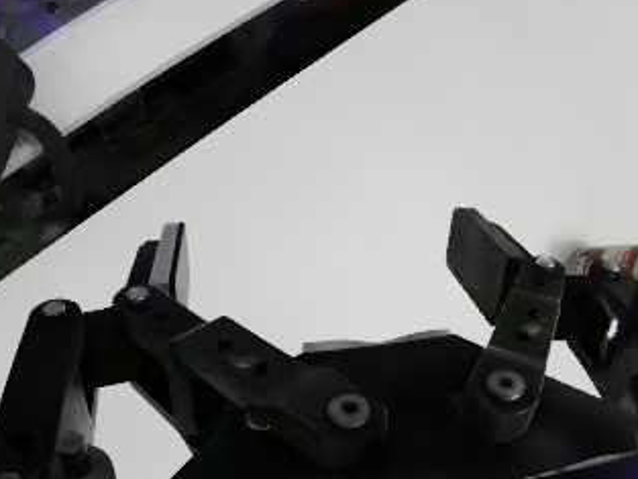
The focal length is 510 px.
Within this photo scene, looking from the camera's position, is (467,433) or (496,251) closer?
(467,433)

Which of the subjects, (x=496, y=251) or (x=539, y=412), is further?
(x=496, y=251)

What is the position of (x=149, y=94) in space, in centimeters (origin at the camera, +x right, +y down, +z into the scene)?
(-36.5, -31.1, 101.8)

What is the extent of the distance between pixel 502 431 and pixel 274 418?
0.035 metres

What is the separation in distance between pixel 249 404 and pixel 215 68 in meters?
1.088

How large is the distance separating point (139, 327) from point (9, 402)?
3.2 cm

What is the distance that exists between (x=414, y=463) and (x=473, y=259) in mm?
88

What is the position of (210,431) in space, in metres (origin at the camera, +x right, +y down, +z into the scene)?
(-0.022, 0.042, 0.104)

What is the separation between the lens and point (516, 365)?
80 mm

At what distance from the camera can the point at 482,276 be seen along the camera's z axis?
145mm

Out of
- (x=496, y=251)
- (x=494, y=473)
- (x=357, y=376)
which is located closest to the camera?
(x=494, y=473)

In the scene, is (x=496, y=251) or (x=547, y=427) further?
(x=496, y=251)

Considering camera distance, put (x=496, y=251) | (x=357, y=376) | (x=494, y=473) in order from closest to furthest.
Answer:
(x=494, y=473) < (x=357, y=376) < (x=496, y=251)

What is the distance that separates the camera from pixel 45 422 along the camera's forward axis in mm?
71

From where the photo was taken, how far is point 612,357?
0.359ft

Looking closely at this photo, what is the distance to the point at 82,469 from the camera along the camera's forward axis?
7.0 centimetres

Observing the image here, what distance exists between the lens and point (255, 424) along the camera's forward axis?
79mm

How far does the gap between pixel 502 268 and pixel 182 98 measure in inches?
40.20

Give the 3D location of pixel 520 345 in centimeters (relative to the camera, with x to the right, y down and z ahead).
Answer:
(3.8, 2.0, 8.8)

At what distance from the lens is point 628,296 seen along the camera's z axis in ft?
0.357

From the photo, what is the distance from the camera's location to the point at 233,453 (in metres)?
0.074

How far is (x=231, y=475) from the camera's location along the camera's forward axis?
7.0cm

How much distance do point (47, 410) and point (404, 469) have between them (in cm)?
5.7
